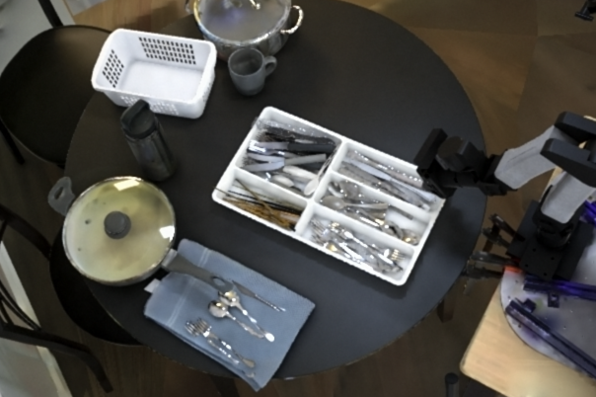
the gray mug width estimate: 11 centimeters
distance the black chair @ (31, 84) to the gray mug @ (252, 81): 88 centimeters
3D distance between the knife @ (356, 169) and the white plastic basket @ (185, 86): 52 centimeters
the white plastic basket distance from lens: 216 centimeters
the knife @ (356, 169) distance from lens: 198 centimeters
